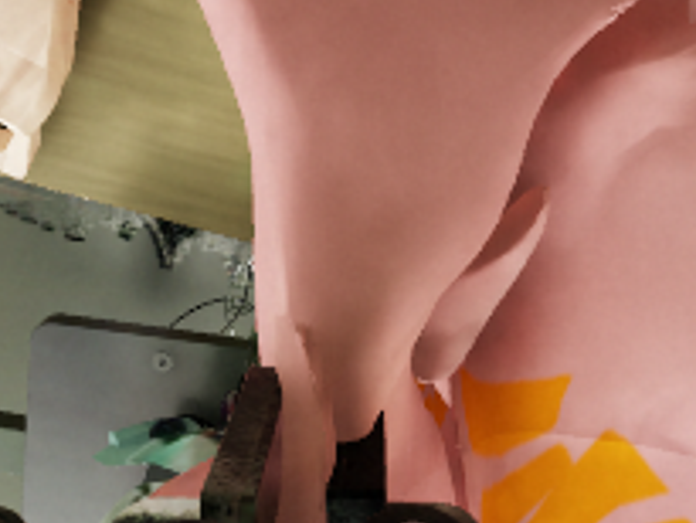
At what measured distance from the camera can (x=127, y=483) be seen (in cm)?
74.2

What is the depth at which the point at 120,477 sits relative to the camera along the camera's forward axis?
74.0 centimetres

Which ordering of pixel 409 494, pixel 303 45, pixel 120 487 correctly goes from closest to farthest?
pixel 303 45
pixel 409 494
pixel 120 487

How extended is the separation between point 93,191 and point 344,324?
0.72m

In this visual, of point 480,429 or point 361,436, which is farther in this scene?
point 480,429

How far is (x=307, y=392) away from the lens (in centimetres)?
9.8

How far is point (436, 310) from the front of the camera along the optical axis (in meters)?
0.12

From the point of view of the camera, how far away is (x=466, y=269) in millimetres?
119

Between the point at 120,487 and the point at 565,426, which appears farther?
the point at 120,487

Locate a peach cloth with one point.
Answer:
[22, 62]

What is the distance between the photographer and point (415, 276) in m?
0.10

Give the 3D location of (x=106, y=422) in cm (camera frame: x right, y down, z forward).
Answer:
(-22.0, 14.6, 72.1)

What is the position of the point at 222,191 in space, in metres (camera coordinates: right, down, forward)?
(-0.124, -0.071, 0.774)

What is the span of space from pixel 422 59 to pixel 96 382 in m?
0.66

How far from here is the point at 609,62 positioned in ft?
0.40

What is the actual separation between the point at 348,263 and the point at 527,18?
0.04 meters

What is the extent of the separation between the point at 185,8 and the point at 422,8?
667 mm

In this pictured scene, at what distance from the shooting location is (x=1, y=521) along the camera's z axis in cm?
8.4
